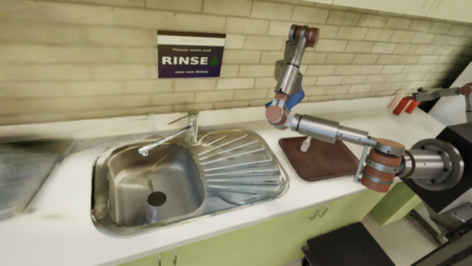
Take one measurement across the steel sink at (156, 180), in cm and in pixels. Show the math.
Real size ≈ 82.9 cm
Edge pixels: (90, 198), (272, 151)
Size in the image = √((272 - 90)² + (198 - 151)²) = 188 px
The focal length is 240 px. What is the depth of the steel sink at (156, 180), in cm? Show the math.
Depth = focal length · real size / size in the image = 240 · 82.9 / 188 = 105.8 cm
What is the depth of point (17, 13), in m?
0.755
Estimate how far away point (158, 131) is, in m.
1.235
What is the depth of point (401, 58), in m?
1.622
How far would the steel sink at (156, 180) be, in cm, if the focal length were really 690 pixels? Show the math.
Depth = focal length · real size / size in the image = 690 · 82.9 / 188 = 304.3 cm
